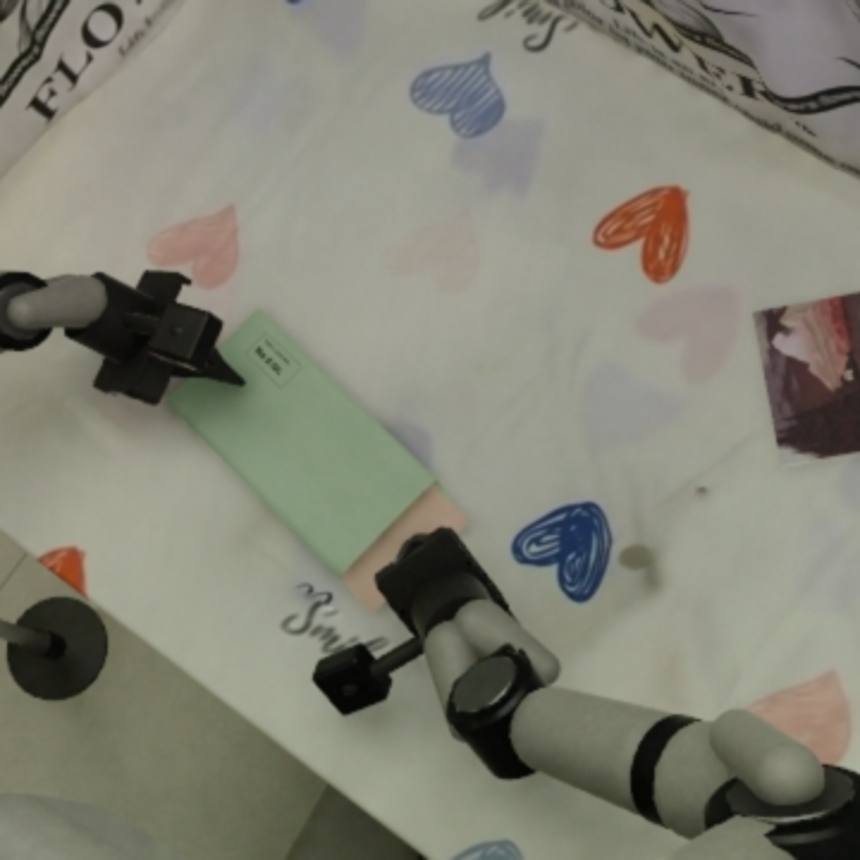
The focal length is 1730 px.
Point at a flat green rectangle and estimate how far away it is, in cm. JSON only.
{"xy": [321, 464], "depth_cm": 137.3}
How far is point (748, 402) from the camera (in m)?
1.343
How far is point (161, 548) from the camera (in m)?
1.385
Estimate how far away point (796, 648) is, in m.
1.287
